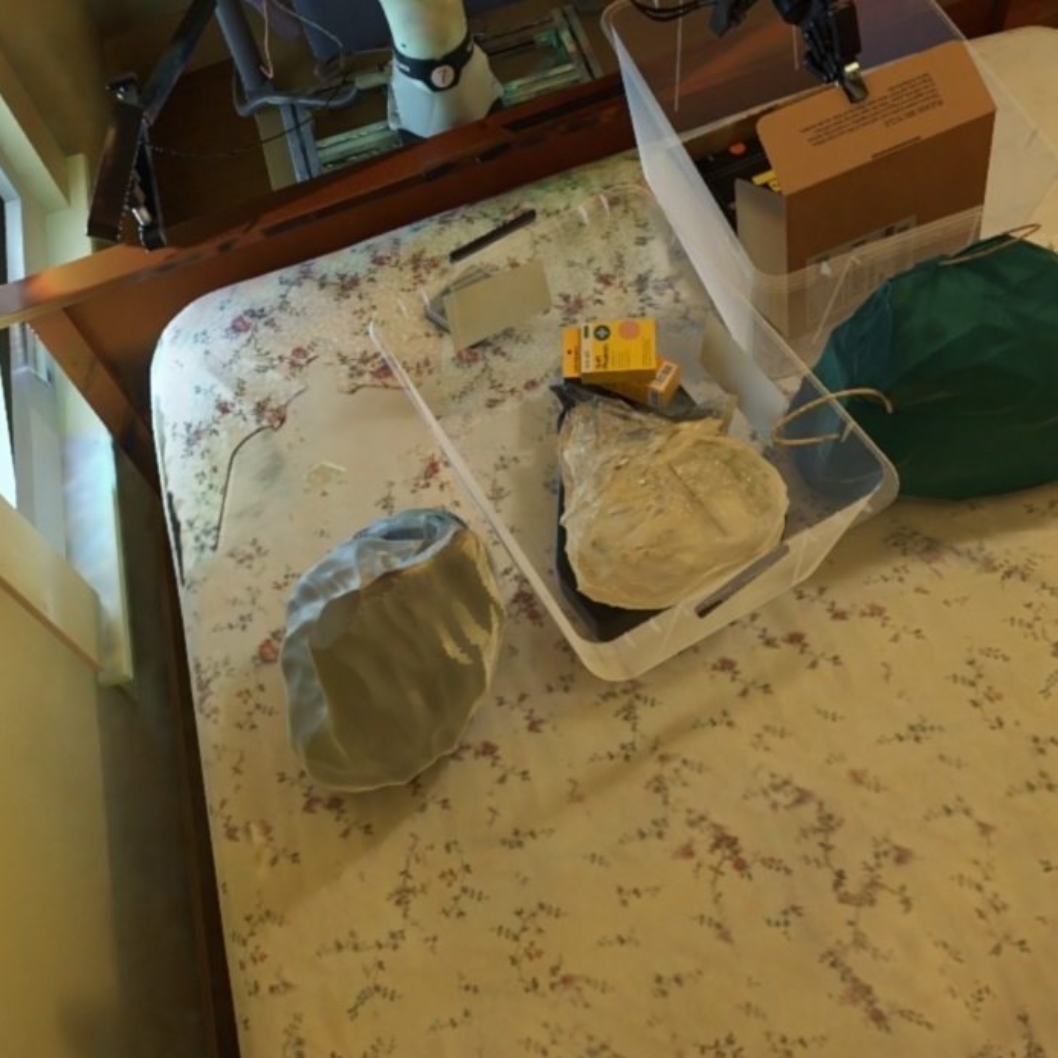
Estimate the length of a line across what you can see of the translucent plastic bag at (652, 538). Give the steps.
Actual size ≈ 24.6 cm
Endpoints: (578, 583), (772, 466)
Size in pixels = √((772 − 578)² + (583 − 466)²) = 227 px
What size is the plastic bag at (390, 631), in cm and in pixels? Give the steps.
Actual size ≈ 30.7 cm
Endpoints: (377, 519), (409, 780)
Size in pixels = √((409 − 377)² + (780 − 519)²) = 263 px
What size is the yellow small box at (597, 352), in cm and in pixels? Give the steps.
Actual size ≈ 11.4 cm
Endpoints: (563, 354), (654, 349)
Size in pixels = √((654 − 563)² + (354 − 349)²) = 91 px
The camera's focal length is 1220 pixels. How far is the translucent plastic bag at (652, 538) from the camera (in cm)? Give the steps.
Distance = focal length × actual size / size in pixels = 1220 × 24.6 / 227 = 132.2 cm
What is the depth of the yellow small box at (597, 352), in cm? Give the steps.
Distance = focal length × actual size / size in pixels = 1220 × 11.4 / 91 = 152.8 cm
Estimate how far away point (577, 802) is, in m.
1.38
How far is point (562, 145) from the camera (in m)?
1.88
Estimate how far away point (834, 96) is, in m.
1.40
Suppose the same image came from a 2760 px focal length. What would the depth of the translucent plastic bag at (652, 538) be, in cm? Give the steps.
Distance = focal length × actual size / size in pixels = 2760 × 24.6 / 227 = 299.1 cm
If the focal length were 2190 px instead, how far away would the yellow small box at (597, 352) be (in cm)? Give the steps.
Distance = focal length × actual size / size in pixels = 2190 × 11.4 / 91 = 274.4 cm
